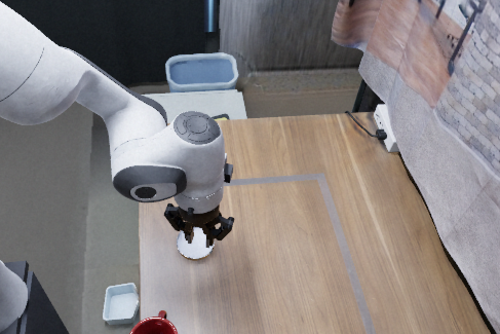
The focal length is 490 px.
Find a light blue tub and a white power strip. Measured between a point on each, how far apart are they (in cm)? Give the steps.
Light blue tub: at (122, 302), depth ≈ 190.9 cm
White power strip: at (391, 144), depth ≈ 130.5 cm
Difference in the image plane ≈ 105.2 cm
Depth difference = 190.9 - 130.5 = 60.4 cm
Straight-line distance = sqrt(difference in the image plane^2 + depth difference^2) = sqrt(105.2^2 + 60.4^2) = 121.3 cm
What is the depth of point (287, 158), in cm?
129.9
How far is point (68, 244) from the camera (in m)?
2.063
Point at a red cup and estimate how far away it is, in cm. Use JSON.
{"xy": [146, 327], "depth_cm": 93.9}
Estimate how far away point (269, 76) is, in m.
2.815
